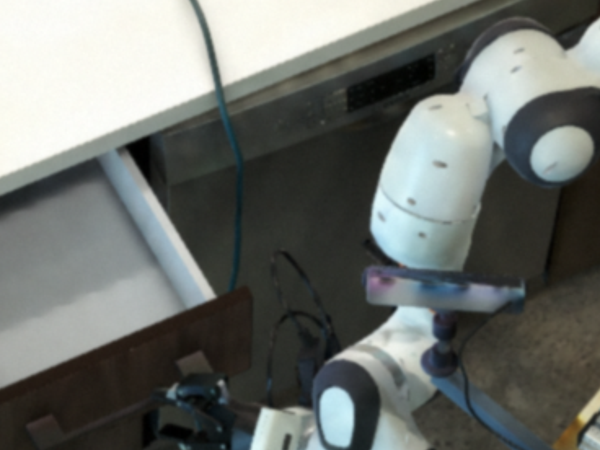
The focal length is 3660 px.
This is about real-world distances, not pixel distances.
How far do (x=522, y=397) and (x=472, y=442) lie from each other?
104 millimetres

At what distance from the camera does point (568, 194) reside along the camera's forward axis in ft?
16.166

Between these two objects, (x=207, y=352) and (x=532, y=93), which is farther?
(x=207, y=352)

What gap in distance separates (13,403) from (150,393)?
159 mm

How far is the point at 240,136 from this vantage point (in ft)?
14.250

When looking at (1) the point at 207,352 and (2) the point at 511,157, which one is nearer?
(2) the point at 511,157

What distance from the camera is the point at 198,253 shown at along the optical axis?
452.7 cm

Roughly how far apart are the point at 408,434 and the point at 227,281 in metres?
0.710

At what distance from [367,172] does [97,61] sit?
0.440 metres

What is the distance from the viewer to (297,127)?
438.0 centimetres

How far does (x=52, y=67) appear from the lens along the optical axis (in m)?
4.278

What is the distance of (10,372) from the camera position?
423.4cm

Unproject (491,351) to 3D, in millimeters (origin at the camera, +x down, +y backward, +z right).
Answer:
(176, -5102, 267)

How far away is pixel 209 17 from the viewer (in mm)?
4327

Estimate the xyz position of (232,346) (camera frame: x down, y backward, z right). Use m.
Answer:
(0.141, -4.231, -0.078)

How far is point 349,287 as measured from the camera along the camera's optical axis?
4.790 meters

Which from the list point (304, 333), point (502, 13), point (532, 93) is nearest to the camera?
point (532, 93)
